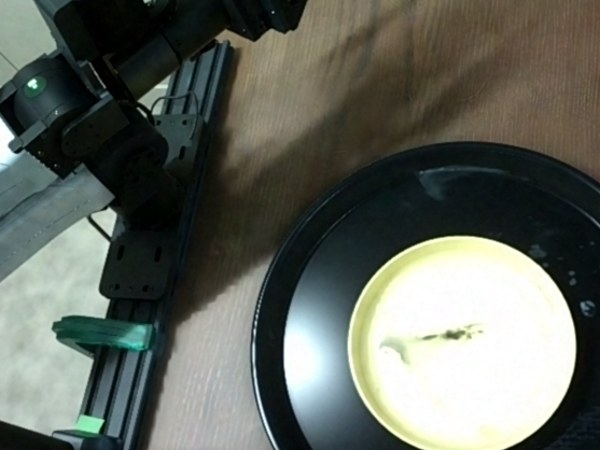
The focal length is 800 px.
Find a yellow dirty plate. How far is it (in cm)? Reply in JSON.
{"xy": [475, 352], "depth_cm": 67.7}
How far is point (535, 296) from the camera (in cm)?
68.4
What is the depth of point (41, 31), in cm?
165.0
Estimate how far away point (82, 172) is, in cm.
66.6
